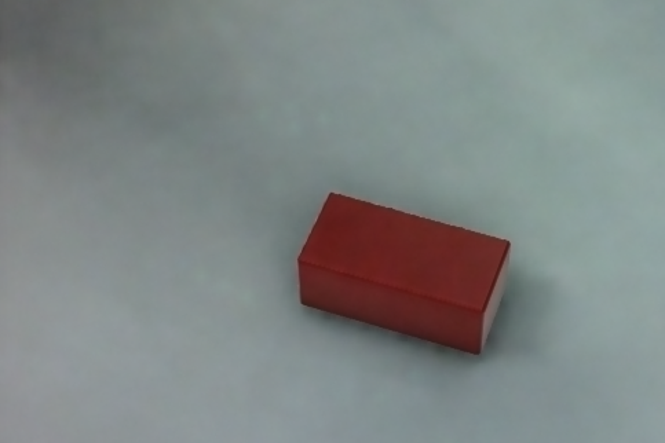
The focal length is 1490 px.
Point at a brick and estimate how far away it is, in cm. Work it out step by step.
Position in the image: (427, 262)
Endpoints: (304, 244), (500, 300)
Apparent span = √((500 − 304)² + (300 − 244)²) = 204 px
Real span ≈ 4.2 cm
Distance = focal length × real span / apparent span = 1490 × 4.2 / 204 = 30.7 cm
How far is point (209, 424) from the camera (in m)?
0.295
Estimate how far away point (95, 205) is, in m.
0.328
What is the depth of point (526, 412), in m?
0.299
